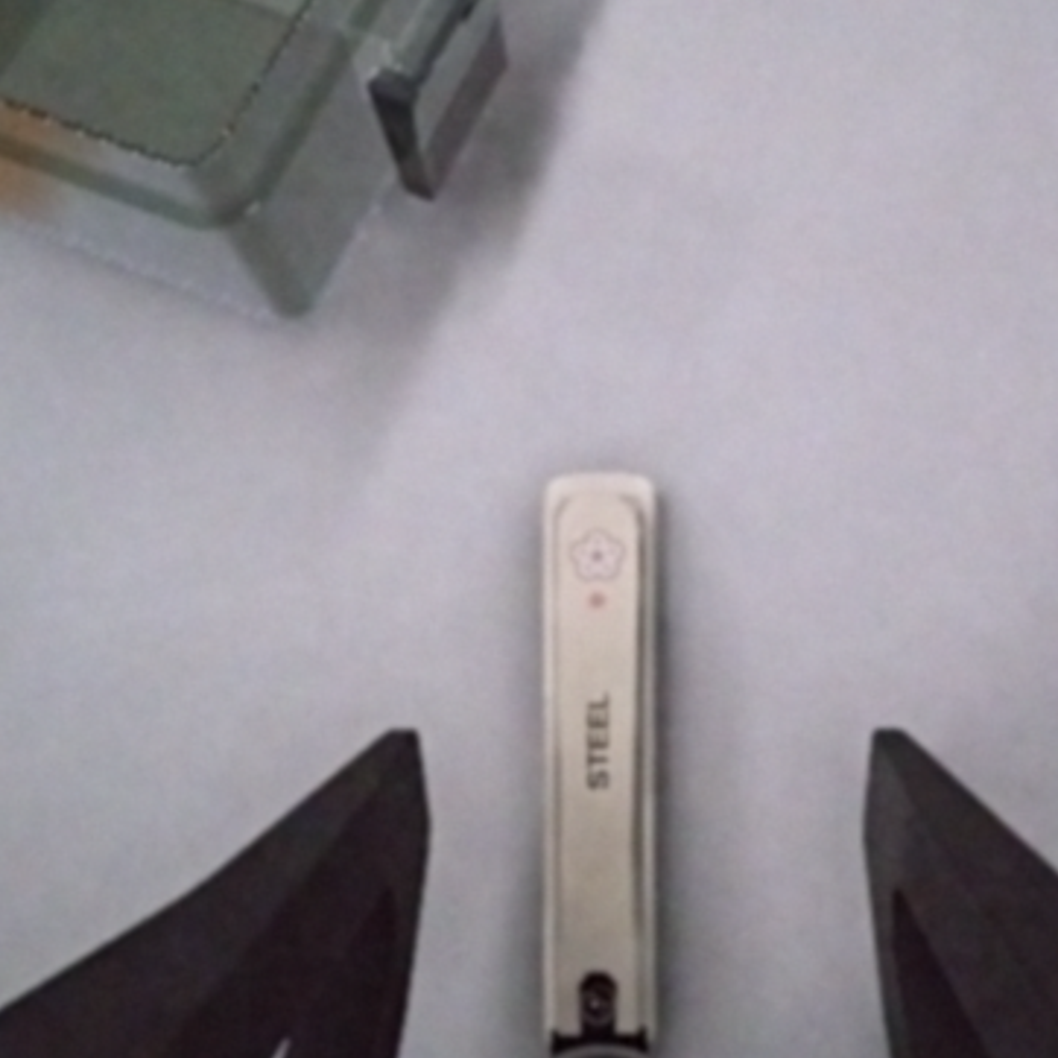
I need the width of the cream nail clipper @ (600, 691).
1.3 centimeters.
Tell me the actual length of the cream nail clipper @ (600, 691).
6.7 centimeters.
How far off is the cream nail clipper @ (600, 691) from whoever took this picture?
13.7 centimeters.
